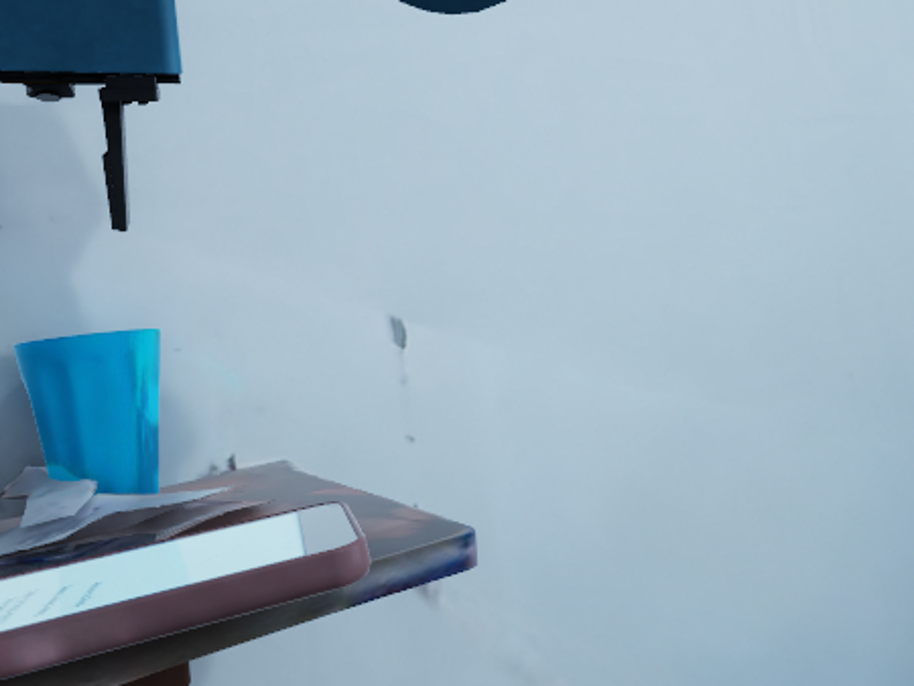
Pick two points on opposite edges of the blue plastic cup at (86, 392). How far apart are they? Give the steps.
Actual size ≈ 7.7 cm
Endpoints: (86, 334), (86, 478)
Size in pixels = 478 − 334 = 144 px
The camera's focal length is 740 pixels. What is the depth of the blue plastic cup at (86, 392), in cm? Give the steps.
Depth = focal length × actual size / size in pixels = 740 × 7.7 / 144 = 39.6 cm
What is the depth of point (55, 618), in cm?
19.1
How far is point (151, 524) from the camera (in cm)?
35.2
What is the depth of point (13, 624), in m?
0.192
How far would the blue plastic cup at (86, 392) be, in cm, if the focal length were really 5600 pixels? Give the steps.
Depth = focal length × actual size / size in pixels = 5600 × 7.7 / 144 = 299.4 cm
